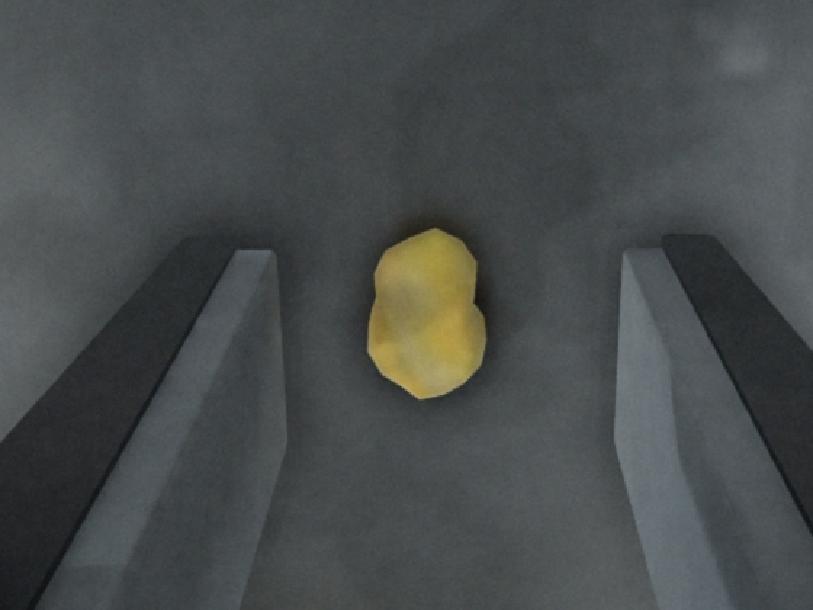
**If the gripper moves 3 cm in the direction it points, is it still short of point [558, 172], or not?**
No.

